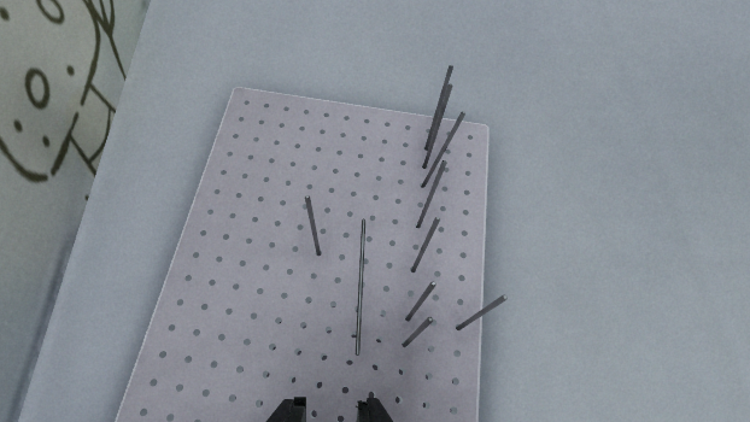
**Question:** Please say if the point at (608, 226) is on the left or right of the tool.
**Answer:** right

**Question:** From the tips of the fingers, how far is it to the point at (223, 177)? No need to be exact.
**Answer:** About 5 in from the point at (223, 177).

**Question:** how far ahead along the gripper direction is the point at (608, 226)
No need to be exact.
**Answer:** About 4 in.

